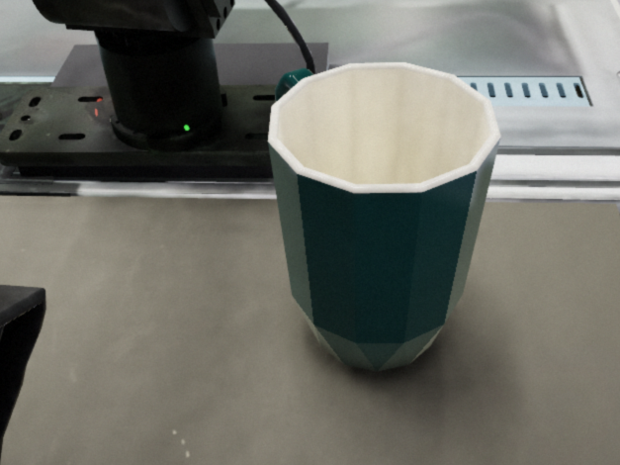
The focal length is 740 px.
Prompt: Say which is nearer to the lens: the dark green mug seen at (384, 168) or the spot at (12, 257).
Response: dark green mug seen at (384, 168)

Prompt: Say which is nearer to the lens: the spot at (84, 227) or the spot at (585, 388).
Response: spot at (585, 388)

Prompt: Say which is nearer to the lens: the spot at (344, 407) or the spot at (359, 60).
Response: spot at (344, 407)

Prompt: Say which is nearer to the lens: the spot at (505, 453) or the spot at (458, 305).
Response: spot at (505, 453)

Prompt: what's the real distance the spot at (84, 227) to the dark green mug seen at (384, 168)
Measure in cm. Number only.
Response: 17.5

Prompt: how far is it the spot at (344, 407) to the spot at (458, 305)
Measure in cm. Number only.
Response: 7.9

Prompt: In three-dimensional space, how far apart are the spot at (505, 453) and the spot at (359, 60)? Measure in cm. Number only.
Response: 31.4

